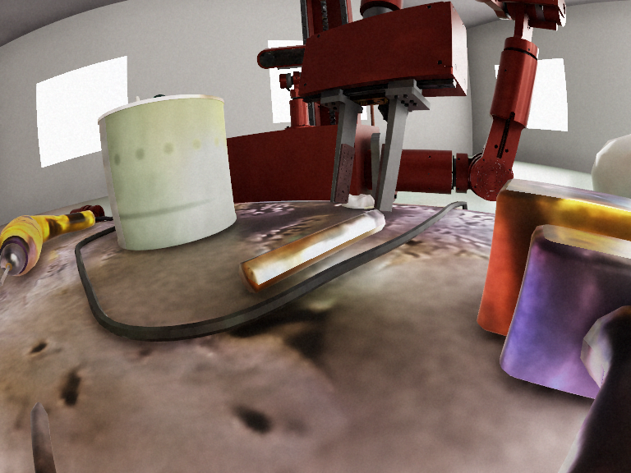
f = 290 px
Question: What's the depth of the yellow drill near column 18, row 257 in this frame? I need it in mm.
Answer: Approximately 168 mm.

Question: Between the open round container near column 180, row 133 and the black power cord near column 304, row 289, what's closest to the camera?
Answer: The black power cord.

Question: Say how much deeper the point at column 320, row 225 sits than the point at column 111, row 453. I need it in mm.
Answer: Approximately 246 mm.

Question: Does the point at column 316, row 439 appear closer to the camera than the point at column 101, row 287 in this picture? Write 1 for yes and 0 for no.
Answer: 1

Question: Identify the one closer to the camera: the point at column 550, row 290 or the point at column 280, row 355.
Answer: The point at column 550, row 290.

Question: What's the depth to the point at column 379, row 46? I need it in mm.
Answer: Approximately 203 mm.

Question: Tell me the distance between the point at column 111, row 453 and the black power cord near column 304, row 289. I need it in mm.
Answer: Approximately 130 mm.

